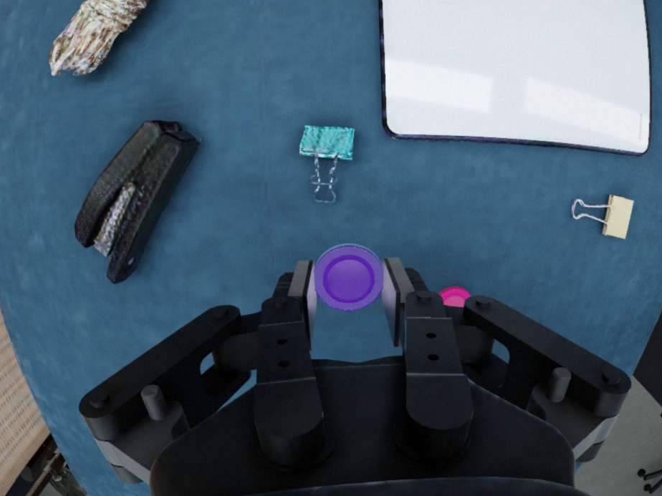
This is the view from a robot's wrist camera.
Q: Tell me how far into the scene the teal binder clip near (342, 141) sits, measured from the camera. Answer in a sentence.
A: The image puts the teal binder clip near (342, 141) at a depth of 220 millimeters.
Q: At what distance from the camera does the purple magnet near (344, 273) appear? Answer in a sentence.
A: From the viewpoint of this photo, the purple magnet near (344, 273) is 154 millimeters away.
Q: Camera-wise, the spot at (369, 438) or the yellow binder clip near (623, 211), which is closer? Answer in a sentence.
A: Of the spot at (369, 438) and the yellow binder clip near (623, 211), the lower depth value goes to the spot at (369, 438).
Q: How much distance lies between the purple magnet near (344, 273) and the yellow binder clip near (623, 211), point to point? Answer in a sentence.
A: The yellow binder clip near (623, 211) lies at a distance from the purple magnet near (344, 273) of about 238 millimeters.
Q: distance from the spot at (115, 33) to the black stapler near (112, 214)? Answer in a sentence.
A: A string stretched from the spot at (115, 33) to the black stapler near (112, 214) would measure 129 millimeters.
